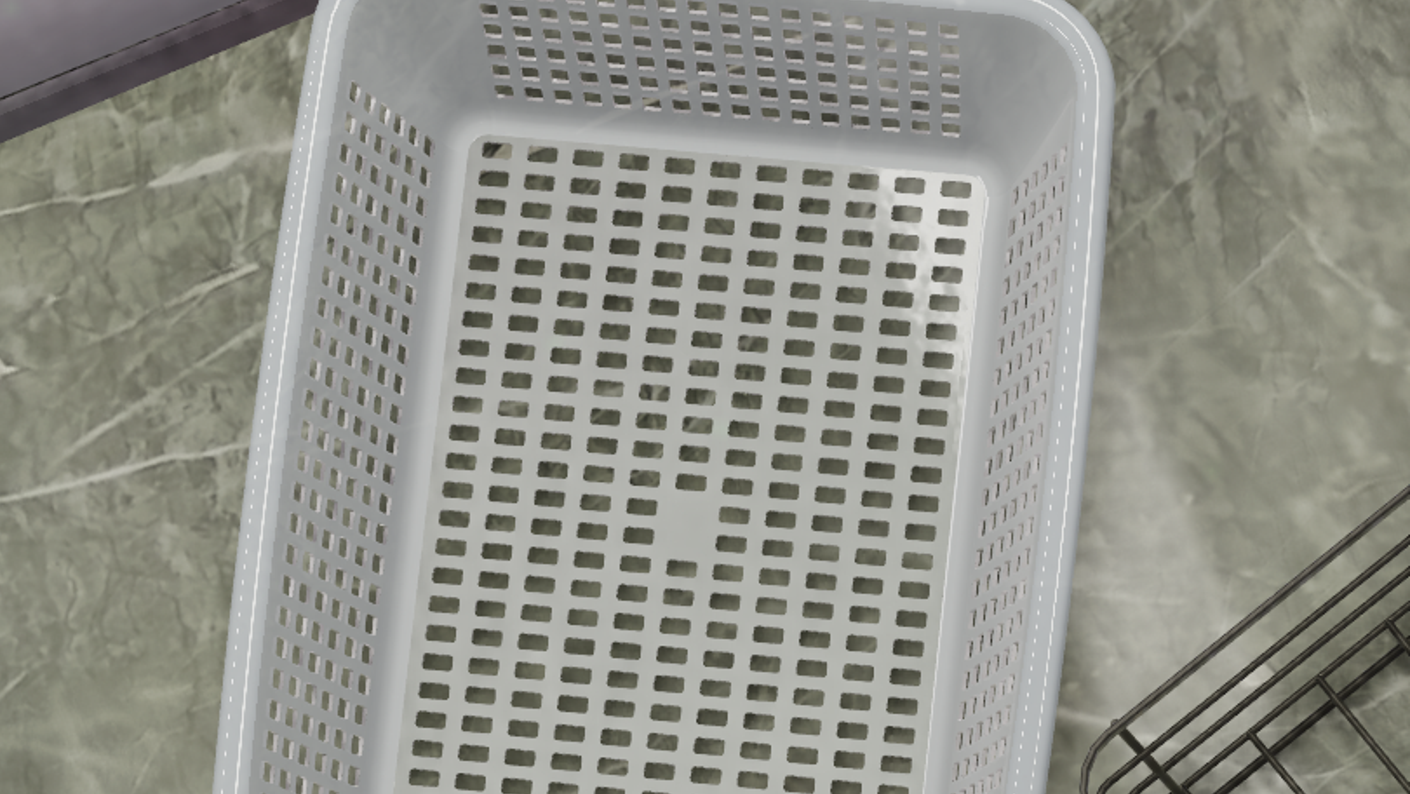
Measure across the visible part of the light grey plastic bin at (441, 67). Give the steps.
True span ≈ 27.2 cm
Edge pixels: (252, 430), (1078, 522)
Span in the image = √((1078 - 252)² + (522 - 430)²) = 831 px
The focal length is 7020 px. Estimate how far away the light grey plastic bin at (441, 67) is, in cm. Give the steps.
Distance = focal length · true span / span in the image = 7020 · 27.2 / 831 = 229.8 cm
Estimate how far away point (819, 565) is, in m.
2.38
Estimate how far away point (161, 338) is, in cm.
242.9
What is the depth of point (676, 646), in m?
2.38
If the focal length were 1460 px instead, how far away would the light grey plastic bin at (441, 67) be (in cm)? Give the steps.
Distance = focal length · true span / span in the image = 1460 · 27.2 / 831 = 47.8 cm
